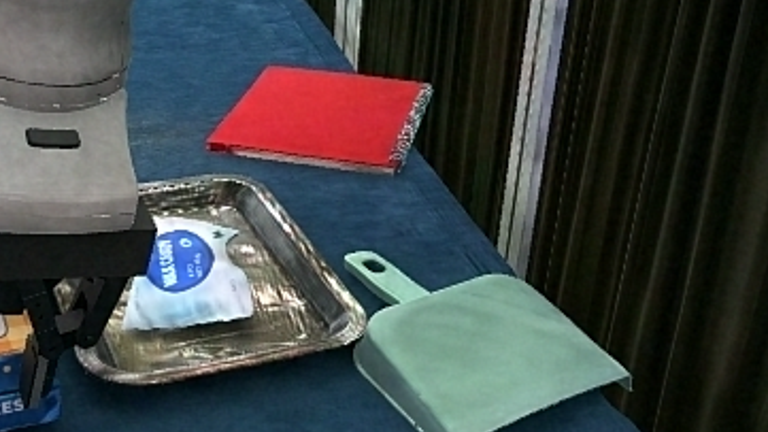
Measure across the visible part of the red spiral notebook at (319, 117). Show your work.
True size ~ 18.0 cm
Endpoints: (234, 107), (416, 130)
Size in the image = sqrt((416 - 234)**2 + (130 - 107)**2) = 183 px
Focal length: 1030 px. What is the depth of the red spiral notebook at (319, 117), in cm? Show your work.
Depth = focal length * true size / size in the image = 1030 * 18.0 / 183 = 101.3 cm
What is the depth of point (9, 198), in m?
0.39
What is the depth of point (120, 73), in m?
0.44
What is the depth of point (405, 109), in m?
1.02
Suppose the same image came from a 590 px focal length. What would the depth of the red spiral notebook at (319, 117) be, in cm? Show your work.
Depth = focal length * true size / size in the image = 590 * 18.0 / 183 = 58.0 cm
